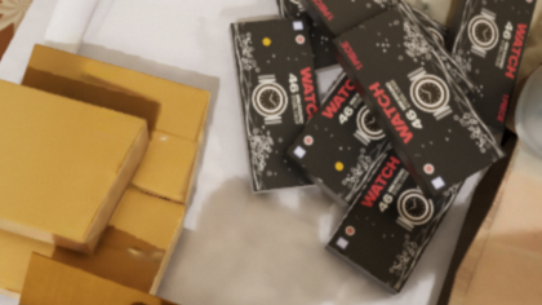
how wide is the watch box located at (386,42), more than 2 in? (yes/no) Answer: Yes.
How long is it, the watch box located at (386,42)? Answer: 7.1 in.
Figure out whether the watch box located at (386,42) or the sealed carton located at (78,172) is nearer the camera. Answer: The sealed carton.
